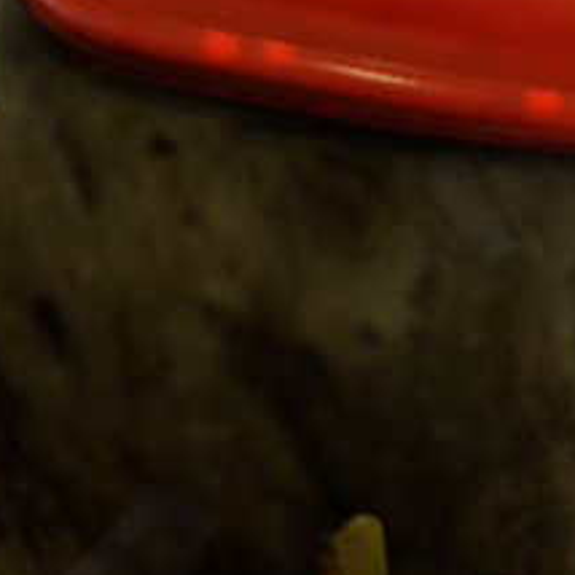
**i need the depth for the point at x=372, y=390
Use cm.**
7.3 centimeters

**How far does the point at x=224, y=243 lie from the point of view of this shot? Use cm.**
7.2 centimeters

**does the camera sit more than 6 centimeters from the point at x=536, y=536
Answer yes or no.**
yes

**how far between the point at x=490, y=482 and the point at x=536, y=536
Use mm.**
17 millimeters

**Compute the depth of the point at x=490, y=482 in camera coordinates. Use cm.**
7.4 centimeters

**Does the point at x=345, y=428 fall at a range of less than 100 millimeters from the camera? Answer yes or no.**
yes

